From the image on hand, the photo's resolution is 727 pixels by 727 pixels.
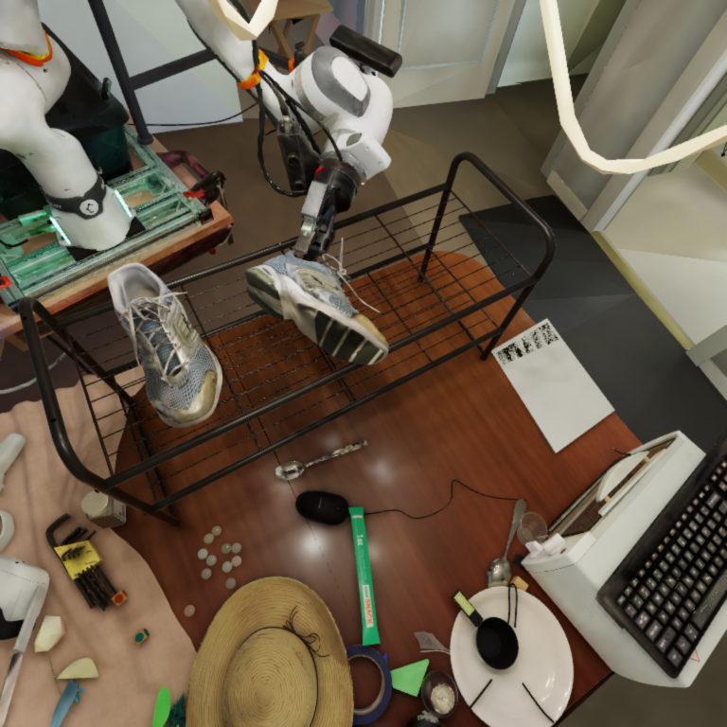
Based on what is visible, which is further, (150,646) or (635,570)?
(150,646)

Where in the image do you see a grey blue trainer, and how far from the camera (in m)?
[315,282], 0.652 m

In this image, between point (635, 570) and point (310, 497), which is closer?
point (635, 570)

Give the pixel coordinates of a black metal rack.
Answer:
(59, 427)

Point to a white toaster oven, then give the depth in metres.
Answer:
[575,545], 0.681 metres

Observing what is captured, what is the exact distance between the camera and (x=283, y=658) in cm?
64.1

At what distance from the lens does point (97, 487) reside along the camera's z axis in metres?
0.54

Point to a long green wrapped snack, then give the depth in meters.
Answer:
[361,549], 0.809 meters

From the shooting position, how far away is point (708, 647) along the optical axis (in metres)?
0.62

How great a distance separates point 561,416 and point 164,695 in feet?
3.10

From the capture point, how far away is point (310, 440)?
938 mm

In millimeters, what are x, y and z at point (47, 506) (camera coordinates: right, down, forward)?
(-617, 280, 824)

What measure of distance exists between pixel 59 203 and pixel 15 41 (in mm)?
320

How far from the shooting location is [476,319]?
1.13m

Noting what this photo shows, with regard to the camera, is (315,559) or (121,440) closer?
(315,559)

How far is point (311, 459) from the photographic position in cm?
91.8

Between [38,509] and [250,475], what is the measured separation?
401 millimetres

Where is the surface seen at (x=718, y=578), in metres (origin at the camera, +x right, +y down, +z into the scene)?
(0.555, 0.337, 0.660)

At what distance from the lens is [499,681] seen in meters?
0.75

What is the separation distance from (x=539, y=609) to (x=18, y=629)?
892mm

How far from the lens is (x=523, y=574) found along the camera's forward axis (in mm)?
839
